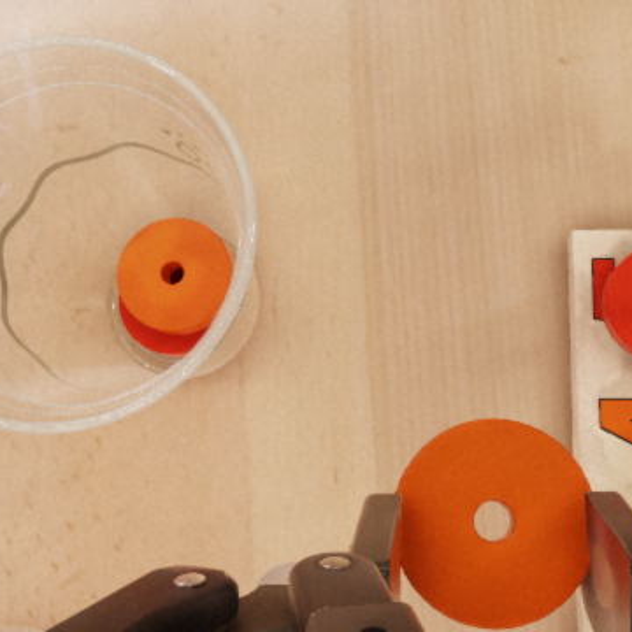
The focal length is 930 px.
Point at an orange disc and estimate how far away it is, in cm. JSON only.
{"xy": [169, 311], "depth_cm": 29.4}
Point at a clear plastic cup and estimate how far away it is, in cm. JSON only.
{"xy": [32, 181], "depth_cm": 26.0}
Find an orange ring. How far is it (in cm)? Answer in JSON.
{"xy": [450, 557], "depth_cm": 16.4}
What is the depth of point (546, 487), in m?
0.166
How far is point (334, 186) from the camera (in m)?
0.325
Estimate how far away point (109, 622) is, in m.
0.105
